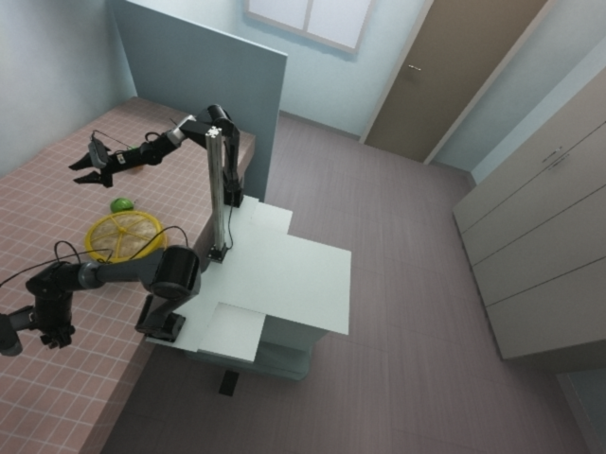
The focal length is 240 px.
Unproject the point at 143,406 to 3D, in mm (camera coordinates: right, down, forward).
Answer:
(-792, 890, 1173)

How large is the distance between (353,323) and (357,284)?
32.1cm

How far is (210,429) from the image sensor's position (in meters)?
1.178

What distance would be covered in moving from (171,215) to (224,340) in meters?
0.569

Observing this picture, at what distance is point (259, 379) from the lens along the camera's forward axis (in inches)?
53.26

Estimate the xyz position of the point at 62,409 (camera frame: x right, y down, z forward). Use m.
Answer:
(-0.601, 0.456, 0.592)

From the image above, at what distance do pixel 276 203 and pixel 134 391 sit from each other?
5.184 feet

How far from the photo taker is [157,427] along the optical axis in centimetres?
113.9

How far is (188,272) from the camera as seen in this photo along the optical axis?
47.6 centimetres

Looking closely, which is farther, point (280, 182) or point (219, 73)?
point (280, 182)

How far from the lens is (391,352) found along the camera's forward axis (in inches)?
63.98

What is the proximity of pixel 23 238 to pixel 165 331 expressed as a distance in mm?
630

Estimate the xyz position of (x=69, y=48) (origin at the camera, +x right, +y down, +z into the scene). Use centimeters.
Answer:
(-103.7, -79.3, 105.0)

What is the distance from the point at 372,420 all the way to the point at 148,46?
2.427 m

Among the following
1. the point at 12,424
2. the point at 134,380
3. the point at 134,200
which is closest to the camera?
the point at 12,424

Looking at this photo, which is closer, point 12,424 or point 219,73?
point 12,424

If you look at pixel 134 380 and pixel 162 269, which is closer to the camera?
pixel 162 269

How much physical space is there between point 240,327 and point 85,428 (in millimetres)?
423

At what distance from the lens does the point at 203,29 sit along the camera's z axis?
3.856ft

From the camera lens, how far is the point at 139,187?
1051 mm

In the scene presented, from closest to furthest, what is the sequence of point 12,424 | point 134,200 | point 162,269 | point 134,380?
point 162,269
point 12,424
point 134,380
point 134,200

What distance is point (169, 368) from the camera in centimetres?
128.8

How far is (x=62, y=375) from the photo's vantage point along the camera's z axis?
629mm
